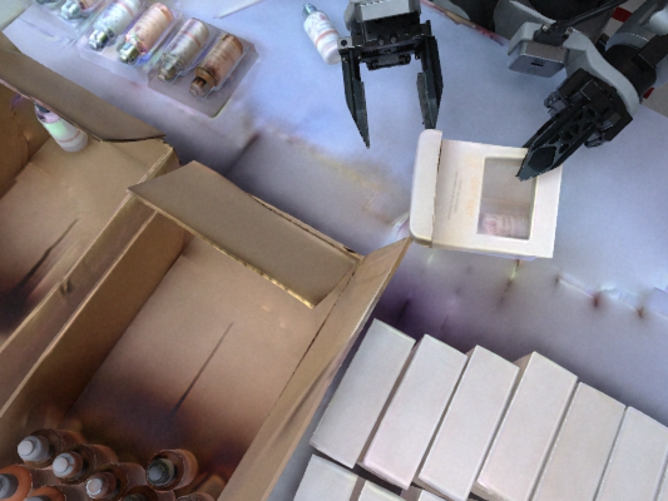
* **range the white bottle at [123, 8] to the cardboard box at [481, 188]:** 431 millimetres
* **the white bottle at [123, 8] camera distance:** 584 millimetres
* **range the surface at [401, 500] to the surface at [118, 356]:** 270 millimetres
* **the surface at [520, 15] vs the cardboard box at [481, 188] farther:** the surface at [520, 15]
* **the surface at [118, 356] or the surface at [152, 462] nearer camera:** the surface at [152, 462]
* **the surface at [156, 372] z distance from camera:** 467 millimetres
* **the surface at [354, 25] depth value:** 438 millimetres
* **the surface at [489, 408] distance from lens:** 382 millimetres
